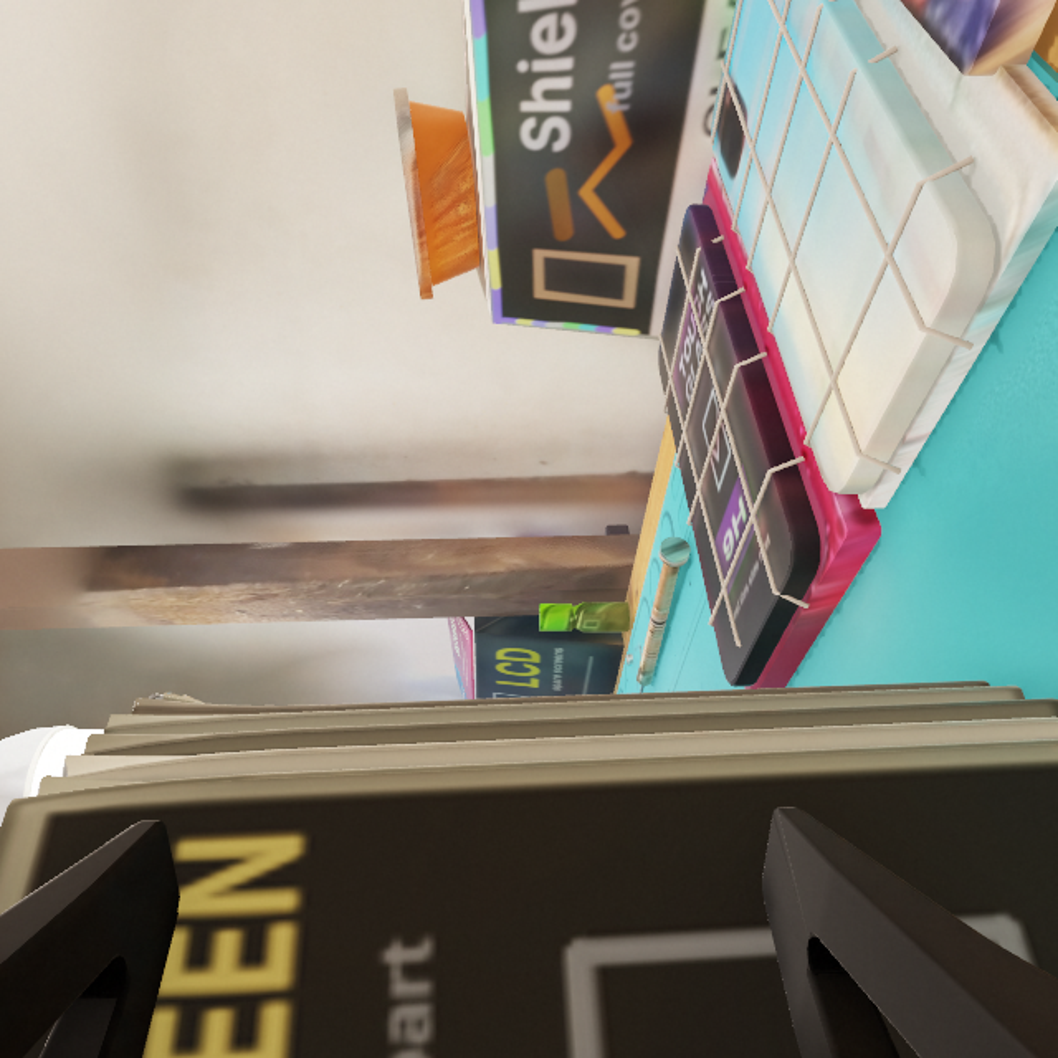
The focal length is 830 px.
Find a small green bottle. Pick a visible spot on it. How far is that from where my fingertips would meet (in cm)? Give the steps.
Where the fingertips would meet: at (475, 852), depth: about 10.4 cm
Small green bottle: at (567, 620), depth: about 54.6 cm
Forward = object depth - fingertip depth = 54.6 - 10.4 = 44.2 cm
Right of the fingertips: about 3.2 cm
Down from the fingertips: about 2.0 cm
Straight-line distance = sqrt(forward^2 + right^2 + down^2) = sqrt(44.2^2 + 3.2^2 + 2.0^2) = 44.4 cm
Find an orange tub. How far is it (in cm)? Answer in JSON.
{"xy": [448, 255], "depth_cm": 37.4}
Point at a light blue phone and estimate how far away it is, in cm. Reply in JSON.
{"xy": [855, 185], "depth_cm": 18.3}
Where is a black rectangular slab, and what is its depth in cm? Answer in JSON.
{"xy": [708, 344], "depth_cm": 28.9}
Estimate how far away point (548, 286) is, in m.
0.36
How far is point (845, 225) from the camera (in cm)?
19.1
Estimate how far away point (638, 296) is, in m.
0.36
